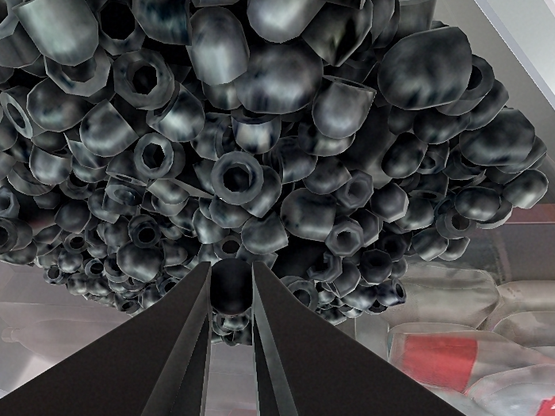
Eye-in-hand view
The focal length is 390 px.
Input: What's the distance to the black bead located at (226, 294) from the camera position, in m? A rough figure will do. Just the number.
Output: 0.10
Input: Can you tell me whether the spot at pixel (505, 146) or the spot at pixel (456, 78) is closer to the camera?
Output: spot at pixel (456, 78)
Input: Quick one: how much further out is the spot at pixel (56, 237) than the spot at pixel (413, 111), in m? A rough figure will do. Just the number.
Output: 0.04
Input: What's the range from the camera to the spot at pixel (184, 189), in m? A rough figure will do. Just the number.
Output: 0.13
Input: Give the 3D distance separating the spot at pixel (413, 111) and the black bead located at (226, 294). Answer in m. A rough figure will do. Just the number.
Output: 0.08
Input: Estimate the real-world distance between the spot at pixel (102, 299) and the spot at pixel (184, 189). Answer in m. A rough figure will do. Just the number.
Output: 0.14
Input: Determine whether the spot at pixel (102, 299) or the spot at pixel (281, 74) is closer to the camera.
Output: spot at pixel (281, 74)
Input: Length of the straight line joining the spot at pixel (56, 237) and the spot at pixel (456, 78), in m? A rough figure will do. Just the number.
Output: 0.16
